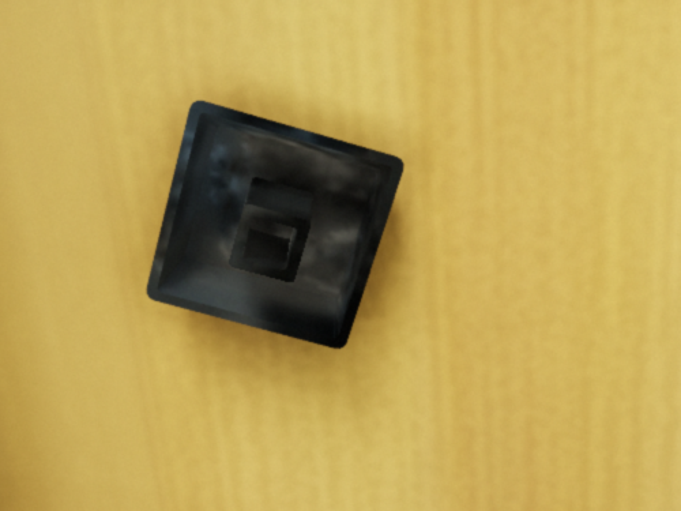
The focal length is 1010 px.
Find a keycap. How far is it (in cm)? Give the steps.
Location: (245, 245)
Endpoints: (168, 197), (374, 256)
Span in pixels = sqrt((374 - 168)^2 + (256 - 197)^2) = 214 px
Real span: about 1.8 cm
Distance = focal length * real span / span in pixels = 1010 * 1.8 / 214 = 8.5 cm
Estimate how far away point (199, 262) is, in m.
0.091
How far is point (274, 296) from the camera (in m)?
0.091
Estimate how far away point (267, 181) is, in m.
0.088
